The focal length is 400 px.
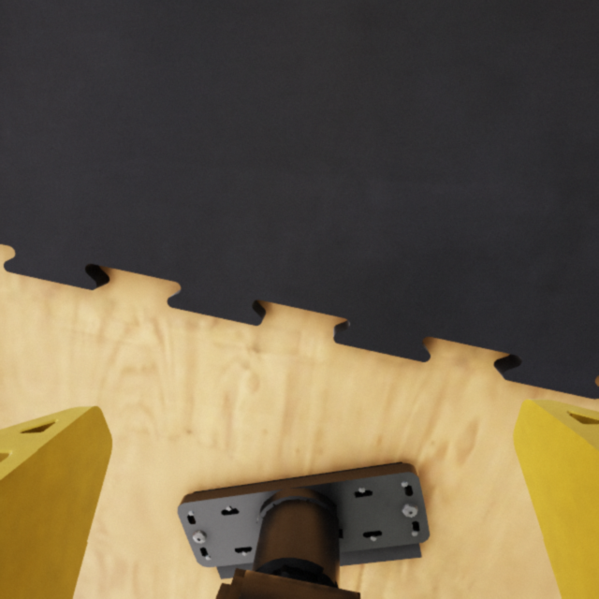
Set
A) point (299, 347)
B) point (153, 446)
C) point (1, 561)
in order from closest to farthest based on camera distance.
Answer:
1. point (1, 561)
2. point (299, 347)
3. point (153, 446)

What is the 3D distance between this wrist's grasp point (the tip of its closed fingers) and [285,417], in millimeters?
234

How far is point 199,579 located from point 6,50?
441mm

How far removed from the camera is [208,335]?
30.3 centimetres

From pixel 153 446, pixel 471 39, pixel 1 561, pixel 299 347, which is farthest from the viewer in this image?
pixel 153 446

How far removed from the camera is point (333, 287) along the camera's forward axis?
0.27 m

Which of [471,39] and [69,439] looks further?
[471,39]

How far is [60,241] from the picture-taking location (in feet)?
0.90

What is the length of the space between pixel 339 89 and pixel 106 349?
251mm

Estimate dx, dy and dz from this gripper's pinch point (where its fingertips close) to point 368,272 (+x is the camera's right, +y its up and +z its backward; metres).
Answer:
(0.043, 0.045, -0.167)

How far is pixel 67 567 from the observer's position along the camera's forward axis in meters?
0.08

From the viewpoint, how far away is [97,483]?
0.09 m

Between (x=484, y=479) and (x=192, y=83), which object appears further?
(x=484, y=479)

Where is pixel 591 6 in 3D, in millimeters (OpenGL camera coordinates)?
(149, 150, -205)

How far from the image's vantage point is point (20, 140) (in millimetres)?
254

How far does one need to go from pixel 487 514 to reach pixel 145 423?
29.1 cm

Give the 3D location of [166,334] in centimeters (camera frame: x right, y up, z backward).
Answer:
(-10.2, -2.7, -30.6)

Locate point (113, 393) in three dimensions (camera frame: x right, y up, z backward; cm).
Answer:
(-15.1, -7.6, -32.5)

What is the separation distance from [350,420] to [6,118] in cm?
31.2

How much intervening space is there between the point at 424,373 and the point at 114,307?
238 mm

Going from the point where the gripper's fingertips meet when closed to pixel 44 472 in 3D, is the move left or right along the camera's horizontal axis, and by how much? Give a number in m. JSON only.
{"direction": "left", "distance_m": 0.049}

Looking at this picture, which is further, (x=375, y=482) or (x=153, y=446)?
(x=153, y=446)

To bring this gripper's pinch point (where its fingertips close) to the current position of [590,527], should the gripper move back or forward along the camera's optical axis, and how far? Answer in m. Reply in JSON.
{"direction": "back", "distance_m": 0.025}

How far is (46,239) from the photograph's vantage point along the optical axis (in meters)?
0.27

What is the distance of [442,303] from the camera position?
26.3cm

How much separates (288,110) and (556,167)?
0.16 m

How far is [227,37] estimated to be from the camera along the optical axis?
0.736 ft
